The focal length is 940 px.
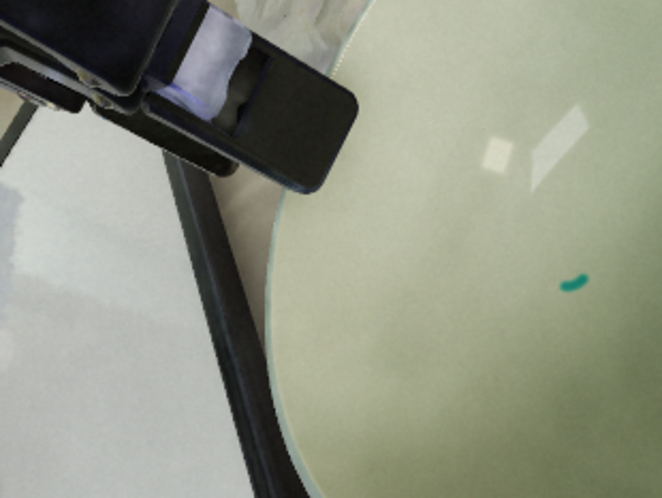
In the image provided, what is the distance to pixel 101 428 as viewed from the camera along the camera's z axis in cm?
37.6

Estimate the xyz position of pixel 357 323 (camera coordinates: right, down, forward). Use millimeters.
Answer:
(6, 17, 211)

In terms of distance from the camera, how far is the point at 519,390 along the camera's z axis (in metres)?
0.214

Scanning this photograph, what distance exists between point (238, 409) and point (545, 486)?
0.446 ft

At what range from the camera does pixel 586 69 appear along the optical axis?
0.729 ft

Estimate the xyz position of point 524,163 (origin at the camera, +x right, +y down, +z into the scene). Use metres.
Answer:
(0.047, -0.020, 0.230)

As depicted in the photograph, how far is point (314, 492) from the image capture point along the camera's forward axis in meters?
0.170

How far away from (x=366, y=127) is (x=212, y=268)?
0.144 m

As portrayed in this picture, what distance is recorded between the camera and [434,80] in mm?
222

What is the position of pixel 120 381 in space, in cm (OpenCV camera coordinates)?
(-8.6, 5.4, 37.7)

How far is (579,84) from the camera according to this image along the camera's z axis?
0.734 feet

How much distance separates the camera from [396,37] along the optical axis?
8.47 inches

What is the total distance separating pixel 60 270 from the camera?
1.511 ft

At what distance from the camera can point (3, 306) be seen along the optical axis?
1.653ft
